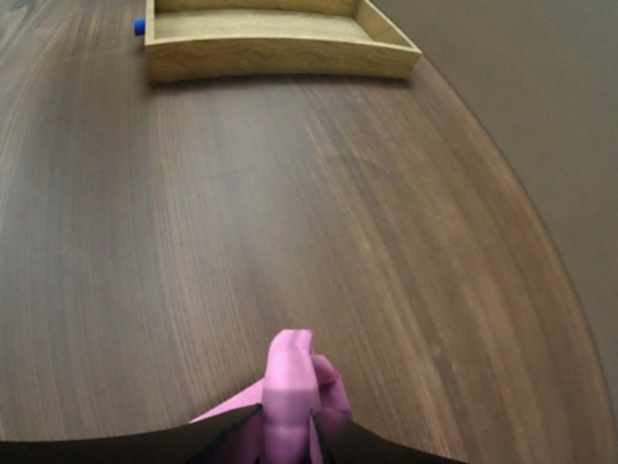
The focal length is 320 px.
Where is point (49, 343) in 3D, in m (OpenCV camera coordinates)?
(-0.150, 0.064, 0.135)

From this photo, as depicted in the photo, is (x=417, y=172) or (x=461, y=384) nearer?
(x=461, y=384)

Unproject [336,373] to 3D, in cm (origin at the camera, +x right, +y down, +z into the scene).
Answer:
(0.7, 3.6, 7.6)

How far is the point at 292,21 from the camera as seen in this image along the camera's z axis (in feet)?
1.156

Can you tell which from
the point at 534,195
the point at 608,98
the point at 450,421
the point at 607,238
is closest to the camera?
the point at 450,421

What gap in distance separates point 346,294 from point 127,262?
0.139 meters

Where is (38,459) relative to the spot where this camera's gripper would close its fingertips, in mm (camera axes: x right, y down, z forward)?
(-17, -29, -52)

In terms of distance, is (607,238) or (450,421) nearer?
(450,421)

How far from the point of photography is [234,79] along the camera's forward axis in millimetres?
273

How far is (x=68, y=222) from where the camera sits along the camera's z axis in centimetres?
17.0

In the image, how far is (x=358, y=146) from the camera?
10.69 inches

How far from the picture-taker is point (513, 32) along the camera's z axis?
0.915 feet

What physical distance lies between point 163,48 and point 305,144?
5.82 inches

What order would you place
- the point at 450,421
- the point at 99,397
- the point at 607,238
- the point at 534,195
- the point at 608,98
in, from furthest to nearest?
the point at 534,195
the point at 607,238
the point at 608,98
the point at 450,421
the point at 99,397

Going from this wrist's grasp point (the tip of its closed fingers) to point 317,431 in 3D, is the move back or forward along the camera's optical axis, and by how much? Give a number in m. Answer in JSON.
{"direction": "back", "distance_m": 0.030}

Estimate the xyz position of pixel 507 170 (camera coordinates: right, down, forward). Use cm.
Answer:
(24.1, -7.5, 33.4)

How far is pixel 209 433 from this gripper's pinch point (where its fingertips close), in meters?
0.038

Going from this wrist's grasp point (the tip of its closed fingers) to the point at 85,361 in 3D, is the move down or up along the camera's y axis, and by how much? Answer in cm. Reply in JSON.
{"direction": "down", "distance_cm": 2.5}

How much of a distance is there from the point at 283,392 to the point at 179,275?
0.460 feet

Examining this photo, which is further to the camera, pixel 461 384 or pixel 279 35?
pixel 279 35

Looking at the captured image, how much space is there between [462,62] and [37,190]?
0.492m

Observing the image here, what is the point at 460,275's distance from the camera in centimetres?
23.7

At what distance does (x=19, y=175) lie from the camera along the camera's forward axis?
0.561 feet

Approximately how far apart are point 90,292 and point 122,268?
2.5 centimetres

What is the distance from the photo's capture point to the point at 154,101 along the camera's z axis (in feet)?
0.775

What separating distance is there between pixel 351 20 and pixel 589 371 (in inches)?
21.72

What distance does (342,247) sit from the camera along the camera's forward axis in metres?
0.218
